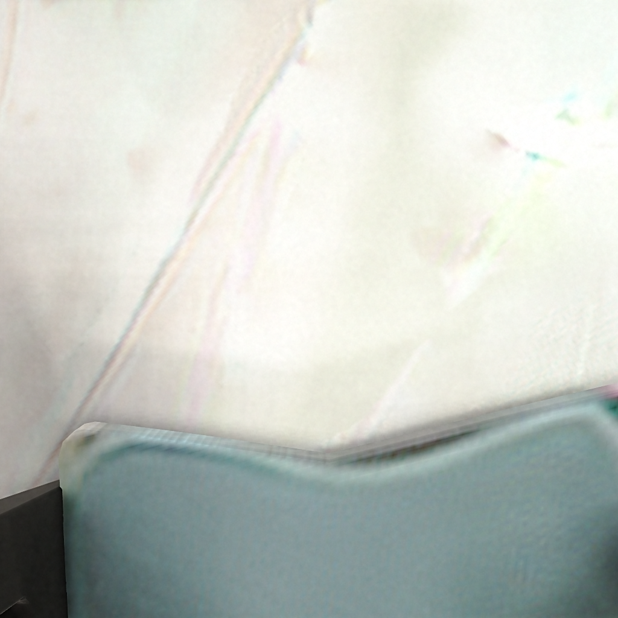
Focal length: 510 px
> How far into the scene is point (x=100, y=392), counting from the camera? Use centimetres.
~7.0 centimetres
> what is distance of point (x=339, y=203) to the camera
Use centimetres.
~6.7 centimetres
> What distance is there between point (x=339, y=203) and point (x=388, y=547)? Use centimetres.
~4.3 centimetres
> Kindly provide the distance between point (x=586, y=586) and point (x=525, y=154). Use centimetres.
~5.4 centimetres
> distance from camera to point (x=602, y=339)? Use centimetres.
~6.9 centimetres
> How far is point (x=602, y=339) to point (x=100, y=392)? Use centimetres.
~6.8 centimetres
> Is point (x=388, y=547) out past 3 centimetres from the camera? Write 1 for yes and 0 for no.
1
> For this image, determine the depth of point (x=586, y=586). Use centimetres.
~6.2 centimetres
